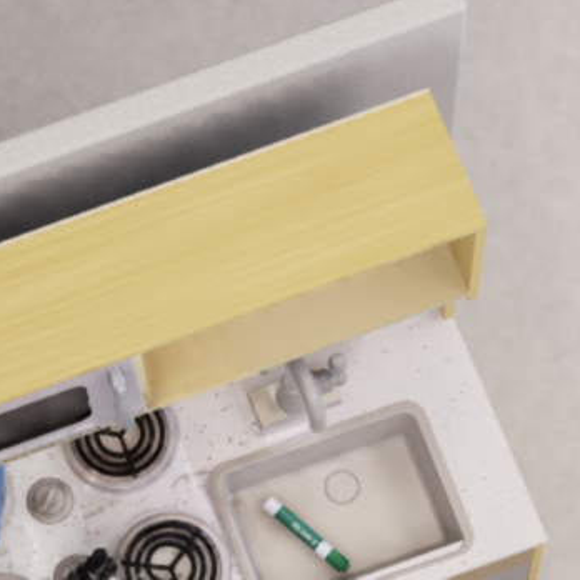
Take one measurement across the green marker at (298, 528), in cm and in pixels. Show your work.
Real span ≈ 9.2 cm
Edge pixels: (266, 501), (328, 553)
Span in pixels = √((328 − 266)² + (553 − 501)²) = 81 px
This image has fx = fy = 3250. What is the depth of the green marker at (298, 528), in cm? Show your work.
Distance from the camera = focal length × real span ÷ span in pixels = 3250 × 9.2 ÷ 81 = 369.1 cm
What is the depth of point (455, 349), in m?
3.71
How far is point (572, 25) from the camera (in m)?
4.47
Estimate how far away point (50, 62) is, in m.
4.54
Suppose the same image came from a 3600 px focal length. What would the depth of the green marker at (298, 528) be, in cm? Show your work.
Distance from the camera = focal length × real span ÷ span in pixels = 3600 × 9.2 ÷ 81 = 408.9 cm
